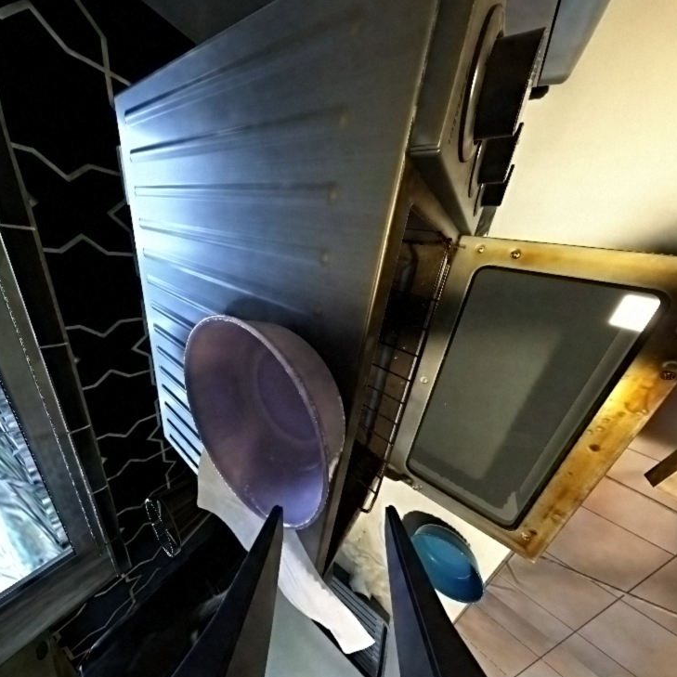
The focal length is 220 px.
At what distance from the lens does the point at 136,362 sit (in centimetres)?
40.5

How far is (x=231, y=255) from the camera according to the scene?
15.5 centimetres

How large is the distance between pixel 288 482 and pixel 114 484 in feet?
1.844

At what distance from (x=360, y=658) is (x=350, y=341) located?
3.231 ft

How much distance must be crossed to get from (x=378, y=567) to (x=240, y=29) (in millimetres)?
814

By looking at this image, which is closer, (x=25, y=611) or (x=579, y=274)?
(x=579, y=274)

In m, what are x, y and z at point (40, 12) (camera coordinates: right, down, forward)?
(-0.311, -0.340, 0.221)

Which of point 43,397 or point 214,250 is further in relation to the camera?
point 43,397

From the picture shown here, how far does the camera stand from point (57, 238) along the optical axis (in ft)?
0.927

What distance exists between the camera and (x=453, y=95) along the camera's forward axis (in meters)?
0.074

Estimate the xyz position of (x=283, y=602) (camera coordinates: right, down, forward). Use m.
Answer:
(-0.214, 1.000, 0.865)

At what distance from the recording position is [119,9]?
25.7 centimetres

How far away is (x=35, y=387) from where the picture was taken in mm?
360

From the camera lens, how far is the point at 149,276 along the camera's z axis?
242mm

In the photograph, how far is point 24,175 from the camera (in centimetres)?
24.8

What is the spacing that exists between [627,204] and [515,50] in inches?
10.03

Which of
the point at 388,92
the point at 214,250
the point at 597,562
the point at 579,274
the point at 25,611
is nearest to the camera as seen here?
the point at 388,92
